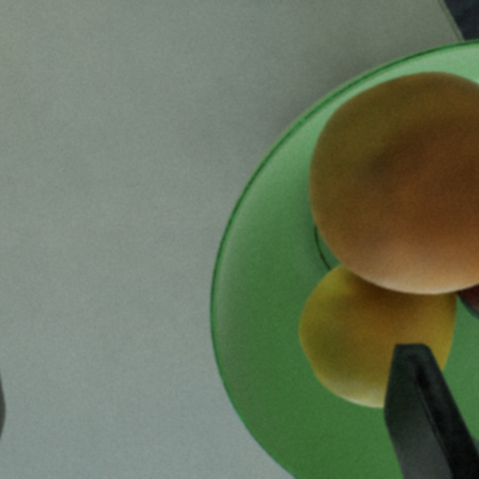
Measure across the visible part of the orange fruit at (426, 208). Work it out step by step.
True size ≈ 6.7 cm
Opposite edges: (426, 71), (426, 294)
Apparent size = 294 - 71 = 223 px
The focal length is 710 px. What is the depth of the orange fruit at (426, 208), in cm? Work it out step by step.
Depth = focal length · true size / apparent size = 710 · 6.7 / 223 = 21.3 cm
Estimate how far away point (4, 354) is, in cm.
30.8
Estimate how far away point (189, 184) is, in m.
0.28
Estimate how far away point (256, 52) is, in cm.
26.5
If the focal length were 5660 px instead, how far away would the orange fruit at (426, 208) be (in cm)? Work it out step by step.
Depth = focal length · true size / apparent size = 5660 · 6.7 / 223 = 170.1 cm
